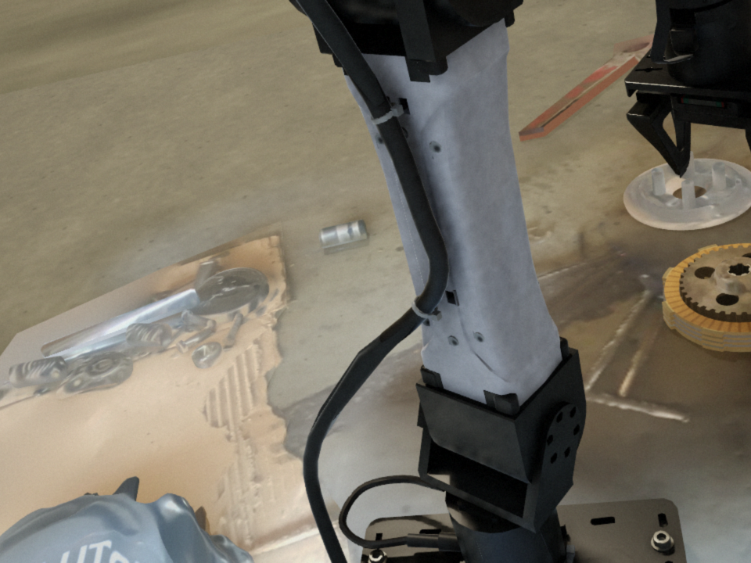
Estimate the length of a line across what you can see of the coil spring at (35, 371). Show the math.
Actual size ≈ 5.5 cm
Edge pixels: (9, 377), (66, 366)
Size in the image = sqrt((66 - 9)^2 + (377 - 366)^2) = 58 px
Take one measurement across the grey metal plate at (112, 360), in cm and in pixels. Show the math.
Actual size ≈ 7.3 cm
Edge pixels: (61, 381), (132, 361)
Size in the image = sqrt((132 - 61)^2 + (381 - 361)^2) = 74 px
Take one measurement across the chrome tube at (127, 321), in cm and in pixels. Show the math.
Actual size ≈ 17.3 cm
Edge pixels: (41, 354), (199, 295)
Size in the image = sqrt((199 - 41)^2 + (354 - 295)^2) = 169 px
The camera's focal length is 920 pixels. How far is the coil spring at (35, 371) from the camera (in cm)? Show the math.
Depth = focal length * actual size / size in the image = 920 * 5.5 / 58 = 87.2 cm
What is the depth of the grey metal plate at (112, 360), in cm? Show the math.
Depth = focal length * actual size / size in the image = 920 * 7.3 / 74 = 90.8 cm
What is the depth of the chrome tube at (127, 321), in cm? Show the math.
Depth = focal length * actual size / size in the image = 920 * 17.3 / 169 = 94.2 cm
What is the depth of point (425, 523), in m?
0.61
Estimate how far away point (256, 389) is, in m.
0.81
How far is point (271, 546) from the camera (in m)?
0.66
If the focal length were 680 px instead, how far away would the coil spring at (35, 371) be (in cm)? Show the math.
Depth = focal length * actual size / size in the image = 680 * 5.5 / 58 = 64.5 cm
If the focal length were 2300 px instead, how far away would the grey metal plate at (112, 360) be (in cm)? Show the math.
Depth = focal length * actual size / size in the image = 2300 * 7.3 / 74 = 226.9 cm
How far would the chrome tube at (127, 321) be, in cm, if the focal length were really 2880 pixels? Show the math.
Depth = focal length * actual size / size in the image = 2880 * 17.3 / 169 = 294.8 cm
